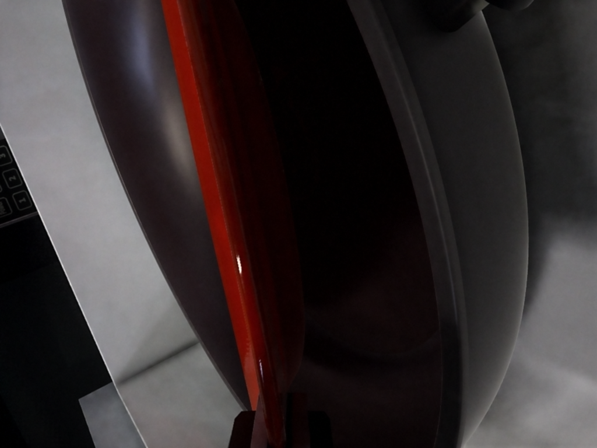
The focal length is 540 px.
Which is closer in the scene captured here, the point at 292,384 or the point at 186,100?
the point at 292,384

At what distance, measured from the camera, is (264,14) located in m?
0.231

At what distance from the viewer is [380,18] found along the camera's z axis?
0.319 ft

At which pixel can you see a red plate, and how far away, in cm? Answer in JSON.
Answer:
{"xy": [238, 125], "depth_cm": 14.6}

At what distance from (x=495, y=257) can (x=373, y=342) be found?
149 mm

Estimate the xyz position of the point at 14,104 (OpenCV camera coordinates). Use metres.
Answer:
(-0.211, -0.088, 0.401)

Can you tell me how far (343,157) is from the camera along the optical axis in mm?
222

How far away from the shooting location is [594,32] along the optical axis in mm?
124

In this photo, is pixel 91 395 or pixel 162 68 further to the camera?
pixel 91 395

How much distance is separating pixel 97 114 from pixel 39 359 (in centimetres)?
30.0

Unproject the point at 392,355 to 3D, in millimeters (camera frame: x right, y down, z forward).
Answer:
(44, 62, 254)

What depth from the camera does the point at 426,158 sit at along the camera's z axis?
0.100 m

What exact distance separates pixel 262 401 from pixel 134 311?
0.359 metres

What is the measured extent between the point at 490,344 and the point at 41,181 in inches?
15.00

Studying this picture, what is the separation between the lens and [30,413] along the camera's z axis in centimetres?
53.6

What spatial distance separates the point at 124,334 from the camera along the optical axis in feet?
1.528

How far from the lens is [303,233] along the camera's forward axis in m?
0.281

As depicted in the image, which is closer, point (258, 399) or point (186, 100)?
point (258, 399)
